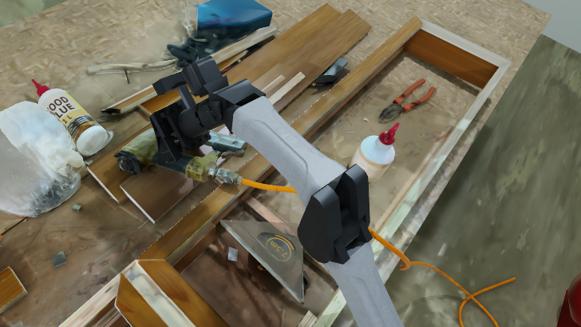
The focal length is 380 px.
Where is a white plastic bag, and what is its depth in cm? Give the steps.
Pixel: (41, 146)
Opposite edges: (11, 106), (77, 172)
Size in pixels = √((77 - 11)² + (172 - 106)²) = 93 px
Real size ≈ 18.5 cm
Distance from the camera = focal length · real size / size in pixels = 380 · 18.5 / 93 = 75.6 cm
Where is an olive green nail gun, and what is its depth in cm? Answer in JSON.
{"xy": [226, 146], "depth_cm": 80.9}
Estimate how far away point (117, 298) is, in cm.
59.8
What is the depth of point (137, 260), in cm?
64.0
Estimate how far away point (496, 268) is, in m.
1.73
